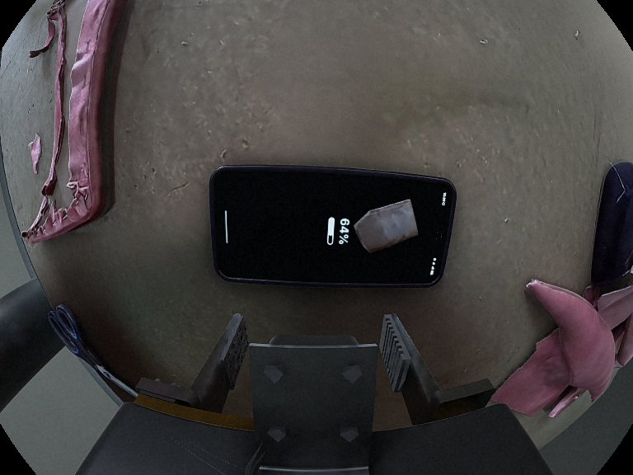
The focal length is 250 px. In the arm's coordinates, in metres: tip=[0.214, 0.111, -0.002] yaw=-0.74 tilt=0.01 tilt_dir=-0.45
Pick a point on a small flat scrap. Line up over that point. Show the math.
Small flat scrap: pixel (400, 228)
Where the gripper would land: (314, 291)
Offset right in the picture ≈ 0.055 m
Offset up in the picture ≈ 0.054 m
Picture right, in the arm's axes = (cos(yaw), sin(yaw)) = (cos(-0.74), sin(-0.74)) = (0.738, -0.674)
Picture up, in the arm's axes = (-sin(yaw), cos(yaw)) = (0.674, 0.738)
Move = offset right · picture right + offset up · picture up = 0.055 · (0.738, -0.674) + 0.054 · (0.674, 0.738) = (0.077, 0.003) m
New position = tip + move = (0.214, 0.111) + (0.077, 0.003) = (0.291, 0.114) m
Distance to move = √(0.077² + 0.003²) = 0.077 m
Lined up already (within 0.02 m)? 0.077 ≥ 0.02, so no
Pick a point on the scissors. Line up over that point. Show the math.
Scissors: pixel (76, 335)
Where the gripper would land: (314, 291)
Offset right in the picture ≈ -0.300 m
Offset up in the picture ≈ -0.081 m
Picture right, in the arm's axes = (cos(yaw), sin(yaw)) = (cos(-0.74), sin(-0.74)) = (0.738, -0.674)
Picture up, in the arm's axes = (-sin(yaw), cos(yaw)) = (0.674, 0.738)
Move = offset right · picture right + offset up · picture up = -0.300 · (0.738, -0.674) + (-0.081) · (0.674, 0.738) = (-0.276, 0.142) m
New position = tip + move = (0.214, 0.111) + (-0.276, 0.142) = (-0.062, 0.253) m
Distance to move = √((-0.276)² + 0.142²) = 0.310 m
Lined up already (within 0.02 m)? 0.310 ≥ 0.02, so no
